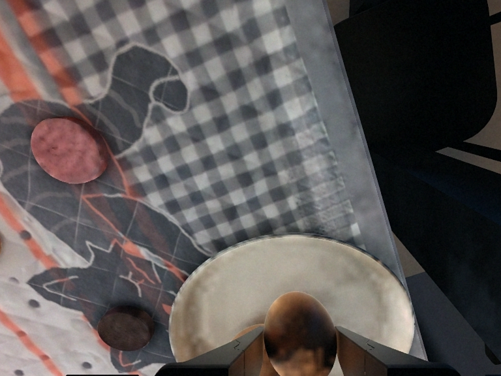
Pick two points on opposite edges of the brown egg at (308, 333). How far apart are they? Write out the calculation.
Real span ≈ 4.2 cm
Edges: (263, 333), (335, 333)
Span in the image = 335 - 263 = 72 px
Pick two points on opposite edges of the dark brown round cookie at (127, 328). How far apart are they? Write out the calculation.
Real span ≈ 4.5 cm
Edges: (102, 316), (150, 340)
Span in the image = √((150 - 102)² + (340 - 316)²) = 54 px
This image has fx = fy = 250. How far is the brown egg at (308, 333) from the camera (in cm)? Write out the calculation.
Distance from the camera = focal length × real span / span in the image = 250 × 4.2 / 72 = 14.6 cm
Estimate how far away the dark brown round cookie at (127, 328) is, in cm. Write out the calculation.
Distance from the camera = focal length × real span / span in the image = 250 × 4.5 / 54 = 20.8 cm
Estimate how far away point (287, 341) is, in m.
0.136
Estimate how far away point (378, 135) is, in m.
0.728
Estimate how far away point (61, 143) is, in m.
0.167
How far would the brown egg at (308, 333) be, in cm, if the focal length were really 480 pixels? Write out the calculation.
Distance from the camera = focal length × real span / span in the image = 480 × 4.2 / 72 = 28.0 cm
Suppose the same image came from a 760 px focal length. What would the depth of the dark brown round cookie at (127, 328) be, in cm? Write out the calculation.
Distance from the camera = focal length × real span / span in the image = 760 × 4.5 / 54 = 63.3 cm
